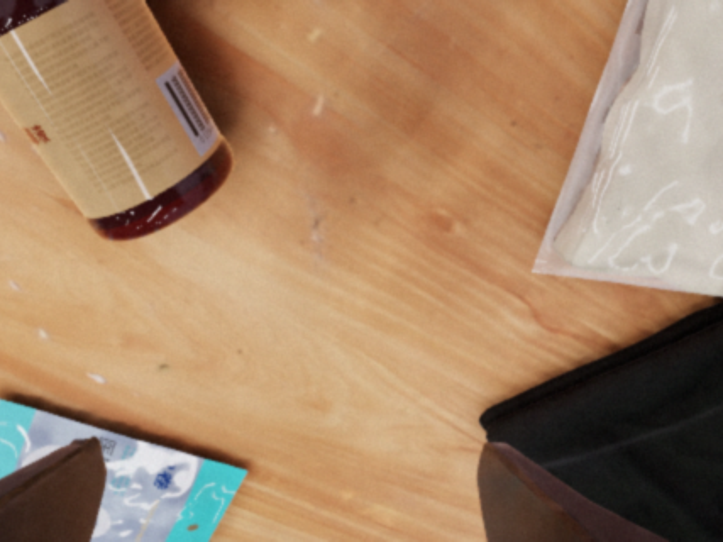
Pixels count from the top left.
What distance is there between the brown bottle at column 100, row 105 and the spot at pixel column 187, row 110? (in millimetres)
23 millimeters.
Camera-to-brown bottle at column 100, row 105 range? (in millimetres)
159 millimeters.
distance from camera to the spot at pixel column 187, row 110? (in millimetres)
174 millimeters.
